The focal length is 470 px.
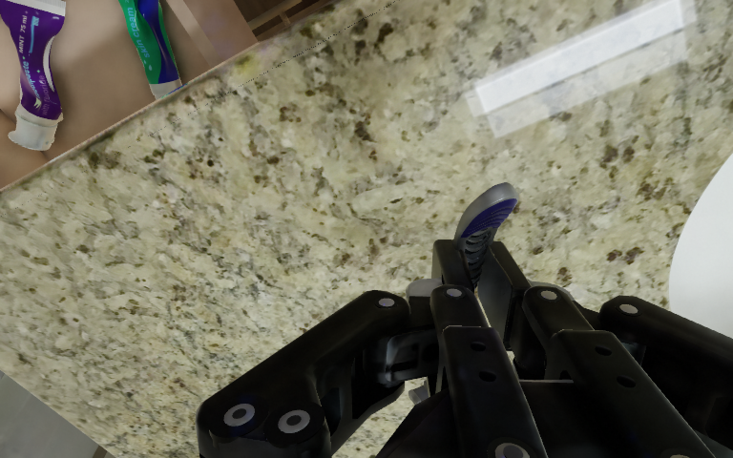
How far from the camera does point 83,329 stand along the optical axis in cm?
37.2

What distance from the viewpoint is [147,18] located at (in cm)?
35.7

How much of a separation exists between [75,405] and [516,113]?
17.77 inches

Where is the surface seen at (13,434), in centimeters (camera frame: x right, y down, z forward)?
(-63.7, 37.1, 84.6)

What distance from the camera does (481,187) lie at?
276 mm

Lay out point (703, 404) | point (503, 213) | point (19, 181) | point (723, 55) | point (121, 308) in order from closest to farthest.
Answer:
point (703, 404) → point (503, 213) → point (723, 55) → point (19, 181) → point (121, 308)

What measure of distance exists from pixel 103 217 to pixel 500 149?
0.255 m

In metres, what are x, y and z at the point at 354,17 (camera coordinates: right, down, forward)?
(-0.006, -0.104, 0.230)

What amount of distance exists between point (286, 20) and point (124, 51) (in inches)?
13.89

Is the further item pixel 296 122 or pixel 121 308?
pixel 121 308

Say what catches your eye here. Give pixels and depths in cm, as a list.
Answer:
- razor (501, 197): 13.0 cm
- purple toothpaste tube (44, 23): 36.8 cm

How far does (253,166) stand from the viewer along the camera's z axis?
279mm

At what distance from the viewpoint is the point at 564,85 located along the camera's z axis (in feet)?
0.787

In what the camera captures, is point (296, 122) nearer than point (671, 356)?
No

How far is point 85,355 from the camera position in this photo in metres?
0.390

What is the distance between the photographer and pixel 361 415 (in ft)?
0.369

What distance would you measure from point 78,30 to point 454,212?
338 mm

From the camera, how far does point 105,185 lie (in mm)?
295
